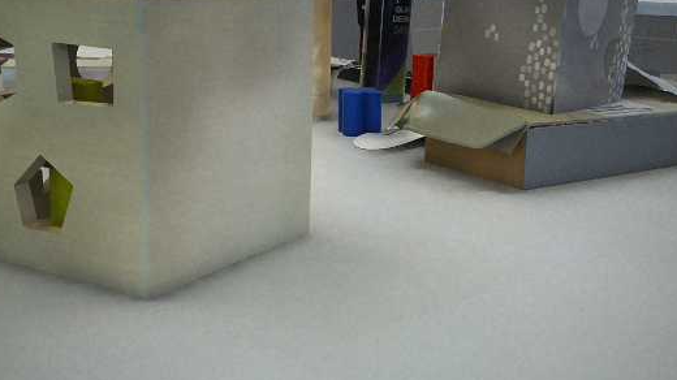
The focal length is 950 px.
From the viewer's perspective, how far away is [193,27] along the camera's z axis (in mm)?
448

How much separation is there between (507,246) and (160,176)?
211mm

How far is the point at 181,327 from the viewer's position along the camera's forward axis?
1.373 ft

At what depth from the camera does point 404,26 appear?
1035 millimetres

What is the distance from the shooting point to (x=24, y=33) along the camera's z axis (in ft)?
1.50

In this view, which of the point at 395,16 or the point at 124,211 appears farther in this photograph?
the point at 395,16

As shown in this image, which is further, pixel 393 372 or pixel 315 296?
pixel 315 296

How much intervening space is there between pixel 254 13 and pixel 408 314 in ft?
0.56

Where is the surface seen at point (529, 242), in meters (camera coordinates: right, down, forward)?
(0.111, 0.031, 0.555)

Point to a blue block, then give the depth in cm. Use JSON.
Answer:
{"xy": [367, 116], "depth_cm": 86.4}

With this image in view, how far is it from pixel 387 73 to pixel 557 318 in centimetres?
63.1

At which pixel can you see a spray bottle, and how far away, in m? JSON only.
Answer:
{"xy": [380, 22], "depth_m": 1.028}

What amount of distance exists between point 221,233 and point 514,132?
0.26 metres

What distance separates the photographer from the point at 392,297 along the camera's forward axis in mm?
461

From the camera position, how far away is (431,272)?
19.63 inches

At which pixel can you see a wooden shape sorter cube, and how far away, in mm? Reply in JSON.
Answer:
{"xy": [195, 119], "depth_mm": 459}

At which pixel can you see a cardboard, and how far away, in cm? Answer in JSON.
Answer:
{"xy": [655, 126], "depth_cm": 74.2}

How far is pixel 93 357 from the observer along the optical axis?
386 mm

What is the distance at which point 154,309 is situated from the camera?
43.9 cm

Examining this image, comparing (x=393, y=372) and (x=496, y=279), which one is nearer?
(x=393, y=372)

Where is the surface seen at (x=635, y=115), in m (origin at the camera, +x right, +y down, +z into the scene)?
(0.226, -0.057, 0.726)
